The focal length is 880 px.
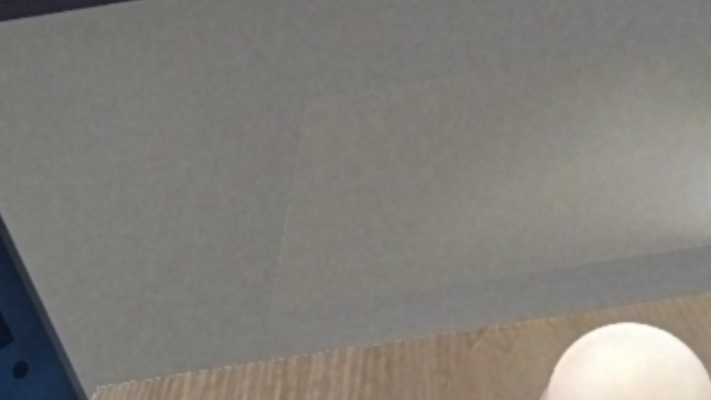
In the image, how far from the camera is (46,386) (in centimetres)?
10.4

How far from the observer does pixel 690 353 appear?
208 millimetres

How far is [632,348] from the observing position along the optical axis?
0.20 m

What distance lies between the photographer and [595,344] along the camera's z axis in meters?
0.21

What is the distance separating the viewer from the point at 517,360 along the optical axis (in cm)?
33.1

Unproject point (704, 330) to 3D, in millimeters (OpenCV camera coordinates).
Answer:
(134, 50, 324)

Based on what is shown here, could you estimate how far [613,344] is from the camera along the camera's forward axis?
207 millimetres

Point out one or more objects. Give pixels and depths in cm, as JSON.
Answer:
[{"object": "white ball", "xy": [618, 370], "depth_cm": 20.1}]

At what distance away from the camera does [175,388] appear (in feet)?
1.17

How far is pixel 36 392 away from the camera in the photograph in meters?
0.10
